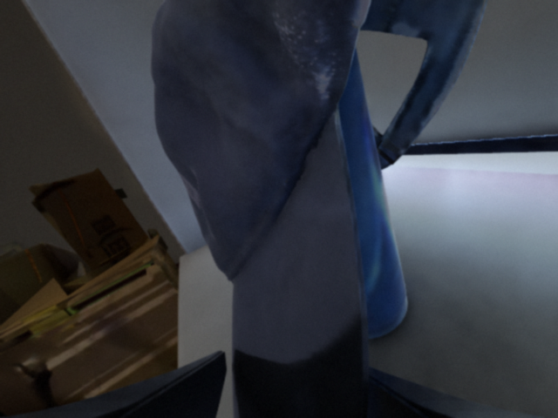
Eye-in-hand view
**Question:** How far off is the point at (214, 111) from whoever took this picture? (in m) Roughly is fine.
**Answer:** 0.09 m

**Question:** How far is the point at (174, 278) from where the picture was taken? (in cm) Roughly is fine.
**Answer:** 67 cm

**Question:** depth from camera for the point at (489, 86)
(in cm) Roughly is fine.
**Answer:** 22 cm

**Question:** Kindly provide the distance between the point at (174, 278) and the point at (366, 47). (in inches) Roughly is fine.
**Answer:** 28 in

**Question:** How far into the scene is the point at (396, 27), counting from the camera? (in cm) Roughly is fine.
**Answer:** 11 cm

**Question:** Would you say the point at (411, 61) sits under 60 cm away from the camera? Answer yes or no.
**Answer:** Yes

